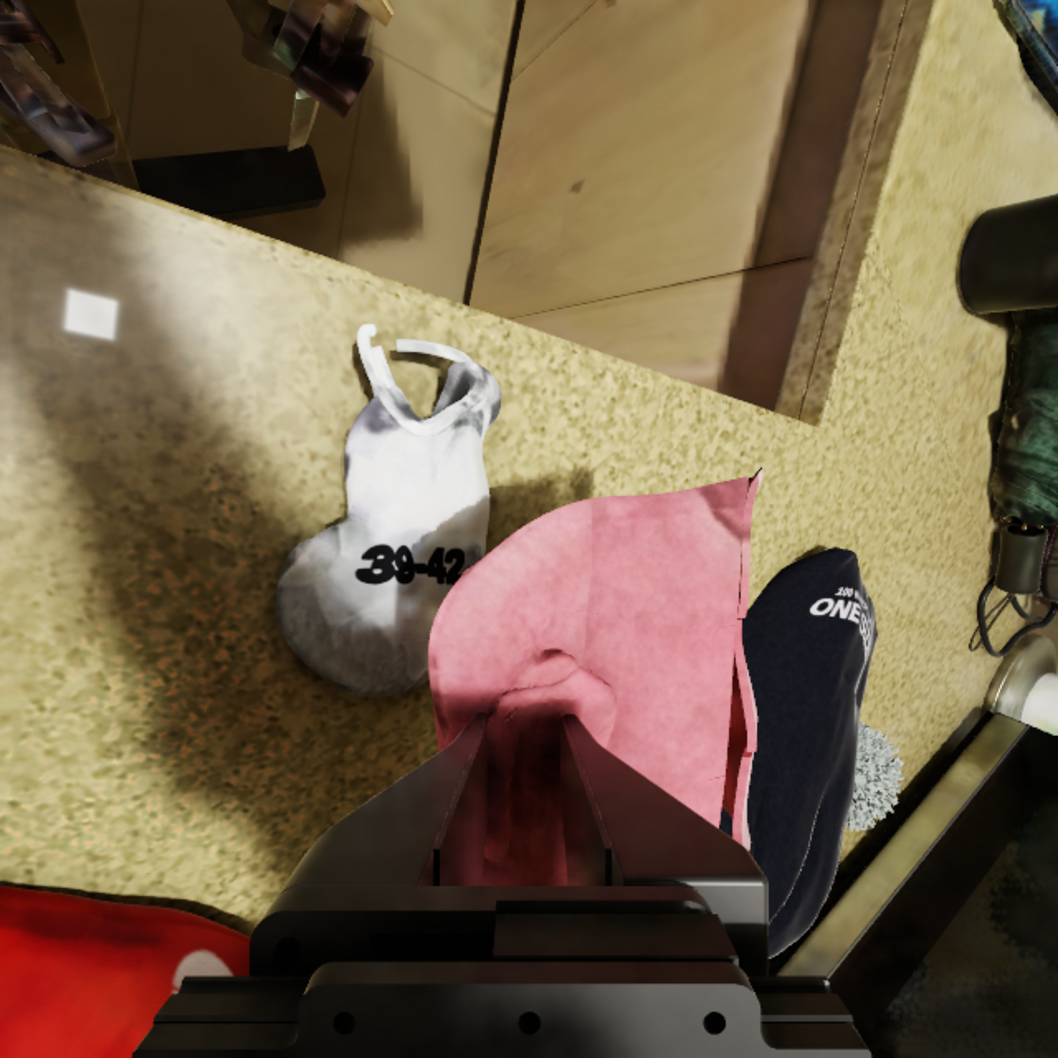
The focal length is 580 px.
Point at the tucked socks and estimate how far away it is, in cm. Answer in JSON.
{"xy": [367, 590], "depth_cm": 22.1}
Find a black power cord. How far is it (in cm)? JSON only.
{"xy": [982, 610], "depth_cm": 56.0}
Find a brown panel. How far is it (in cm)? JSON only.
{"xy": [536, 32], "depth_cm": 89.8}
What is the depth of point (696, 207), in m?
0.559
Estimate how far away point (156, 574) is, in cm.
21.3
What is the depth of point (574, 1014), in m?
0.062
